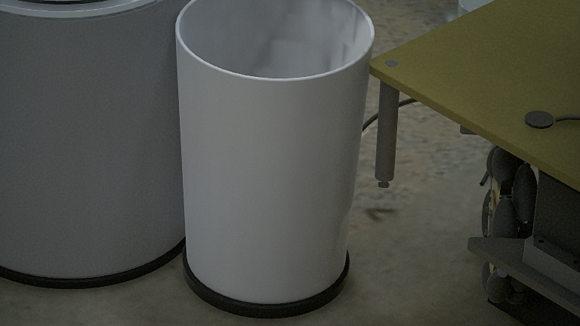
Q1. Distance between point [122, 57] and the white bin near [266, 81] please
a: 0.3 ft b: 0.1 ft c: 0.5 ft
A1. c

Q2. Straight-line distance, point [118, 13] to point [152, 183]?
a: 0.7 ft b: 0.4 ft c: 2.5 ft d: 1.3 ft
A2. a

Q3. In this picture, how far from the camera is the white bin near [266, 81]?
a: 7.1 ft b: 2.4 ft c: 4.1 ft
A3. a

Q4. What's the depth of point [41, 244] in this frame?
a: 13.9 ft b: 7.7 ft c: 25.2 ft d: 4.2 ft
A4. b

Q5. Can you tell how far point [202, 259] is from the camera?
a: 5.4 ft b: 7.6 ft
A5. b

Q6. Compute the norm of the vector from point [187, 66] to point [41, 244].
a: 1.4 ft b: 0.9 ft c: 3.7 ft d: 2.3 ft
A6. b

